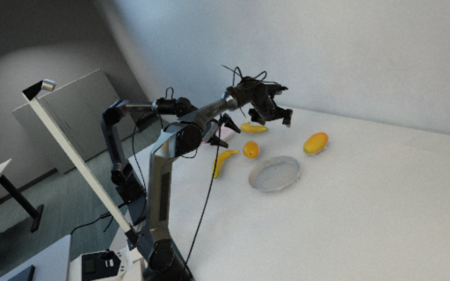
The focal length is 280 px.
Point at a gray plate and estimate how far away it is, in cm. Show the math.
Location: (276, 181)
Edge pixels: (251, 186), (299, 162)
Apparent size = sqrt((299 - 251)^2 + (186 - 162)^2) = 54 px
Real size ≈ 18.1 cm
Depth = focal length * real size / apparent size = 280 * 18.1 / 54 = 93.9 cm
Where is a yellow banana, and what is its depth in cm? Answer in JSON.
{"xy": [244, 126], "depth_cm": 131.7}
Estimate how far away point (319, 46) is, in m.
1.02
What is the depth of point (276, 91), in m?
0.89
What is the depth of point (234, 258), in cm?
72.6
